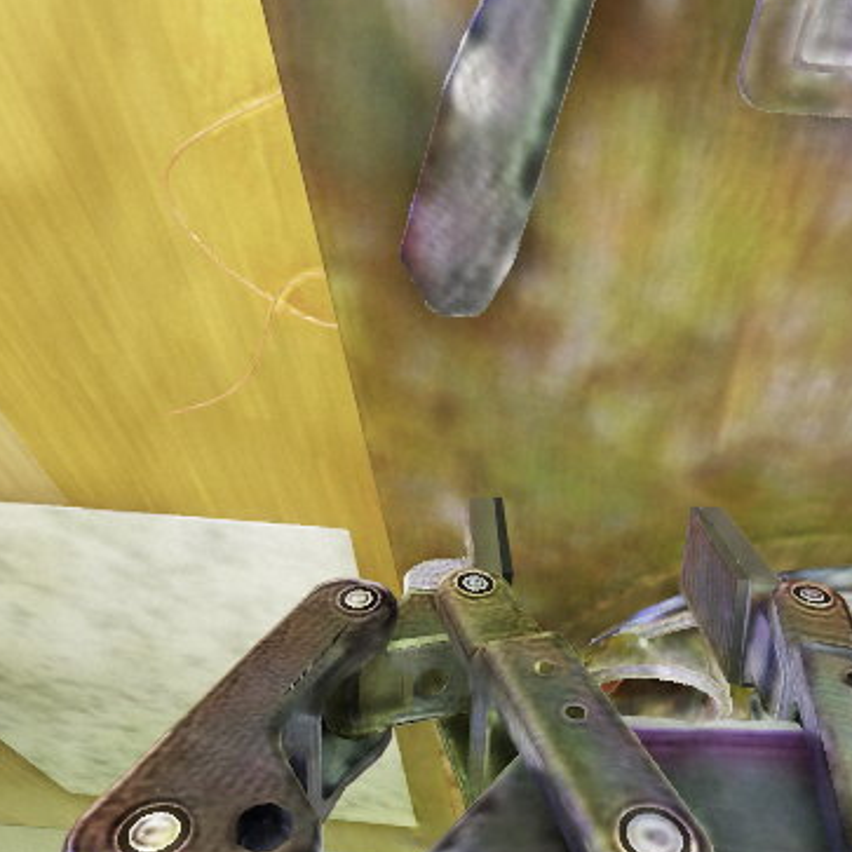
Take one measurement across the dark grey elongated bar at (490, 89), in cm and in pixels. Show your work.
Actual size ≈ 2.6 cm
Opposite edges: (446, 76), (560, 111)
Size in the image = sqrt((560 - 446)^2 + (111 - 76)^2) = 119 px
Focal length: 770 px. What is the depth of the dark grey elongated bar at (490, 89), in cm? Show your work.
Depth = focal length * actual size / size in the image = 770 * 2.6 / 119 = 16.8 cm
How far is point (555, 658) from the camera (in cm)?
9.8
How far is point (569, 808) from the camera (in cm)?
7.6
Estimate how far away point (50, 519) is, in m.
1.74
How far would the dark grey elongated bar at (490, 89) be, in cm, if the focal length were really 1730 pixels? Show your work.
Depth = focal length * actual size / size in the image = 1730 * 2.6 / 119 = 37.8 cm
